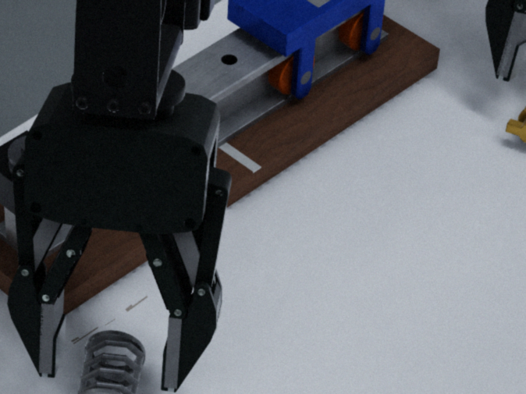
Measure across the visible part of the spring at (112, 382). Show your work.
Physical size ≈ 2.7 cm
Edge pixels: (81, 376), (138, 387)
Size in the image = √((138 − 81)² + (387 − 376)²) = 58 px
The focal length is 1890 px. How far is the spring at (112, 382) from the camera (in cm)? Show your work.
Distance from the camera = focal length × physical size ÷ size in the image = 1890 × 2.7 ÷ 58 = 88.0 cm
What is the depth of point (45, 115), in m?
0.82
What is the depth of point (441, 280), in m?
0.96
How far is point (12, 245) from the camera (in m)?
0.96
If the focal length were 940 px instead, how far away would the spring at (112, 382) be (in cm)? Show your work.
Distance from the camera = focal length × physical size ÷ size in the image = 940 × 2.7 ÷ 58 = 43.8 cm
